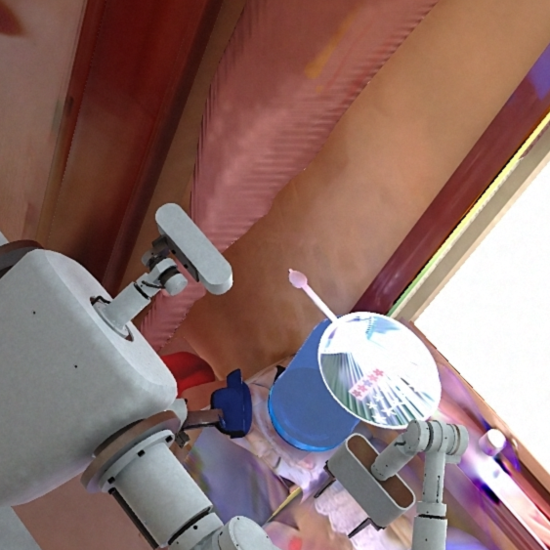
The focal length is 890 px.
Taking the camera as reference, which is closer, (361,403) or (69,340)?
(69,340)

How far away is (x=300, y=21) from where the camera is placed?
1.544 m

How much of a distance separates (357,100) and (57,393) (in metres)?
0.853

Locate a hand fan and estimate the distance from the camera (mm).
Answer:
(366,375), 1778 mm

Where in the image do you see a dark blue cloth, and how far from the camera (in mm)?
(235, 392), 1966 mm

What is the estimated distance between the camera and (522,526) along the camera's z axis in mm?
1851

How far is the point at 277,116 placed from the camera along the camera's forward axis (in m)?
1.697

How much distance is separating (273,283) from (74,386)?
966 mm

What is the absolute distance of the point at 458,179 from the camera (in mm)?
1627

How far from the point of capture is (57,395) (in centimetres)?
123.3

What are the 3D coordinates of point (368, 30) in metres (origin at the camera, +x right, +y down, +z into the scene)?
(0.155, -0.403, 1.483)

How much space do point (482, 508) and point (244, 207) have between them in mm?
821

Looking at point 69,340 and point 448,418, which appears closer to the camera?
point 69,340

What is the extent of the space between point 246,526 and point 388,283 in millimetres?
763

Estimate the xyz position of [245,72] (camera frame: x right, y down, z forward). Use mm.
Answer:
(-55, -378, 1683)

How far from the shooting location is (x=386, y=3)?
143.6 centimetres

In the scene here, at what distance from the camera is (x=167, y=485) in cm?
123.2

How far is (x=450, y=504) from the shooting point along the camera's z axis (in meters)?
1.991

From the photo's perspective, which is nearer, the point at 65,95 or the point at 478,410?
the point at 478,410
